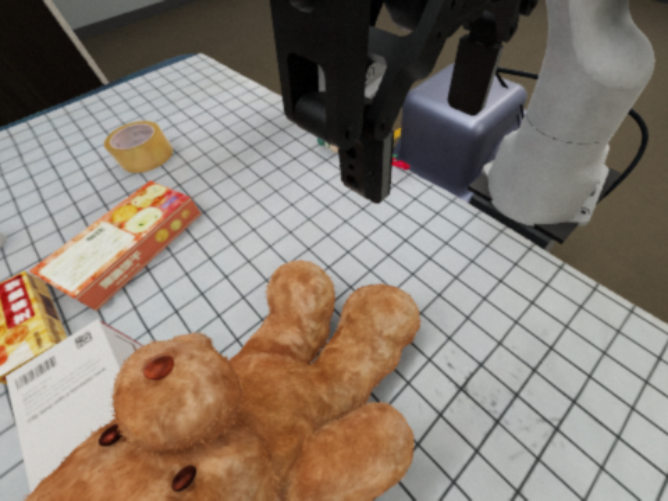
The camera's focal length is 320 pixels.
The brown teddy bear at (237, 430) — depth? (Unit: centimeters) ~21.7 cm
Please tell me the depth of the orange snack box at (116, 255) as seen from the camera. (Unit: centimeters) ~48.5 cm
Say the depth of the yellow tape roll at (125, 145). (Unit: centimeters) ~68.2 cm
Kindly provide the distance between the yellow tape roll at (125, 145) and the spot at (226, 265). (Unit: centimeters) ~38.0 cm
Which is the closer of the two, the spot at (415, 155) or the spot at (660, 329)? the spot at (660, 329)
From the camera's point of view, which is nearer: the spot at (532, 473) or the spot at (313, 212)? the spot at (532, 473)
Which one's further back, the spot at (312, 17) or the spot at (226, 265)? the spot at (226, 265)
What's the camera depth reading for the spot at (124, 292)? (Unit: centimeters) ~49.9 cm
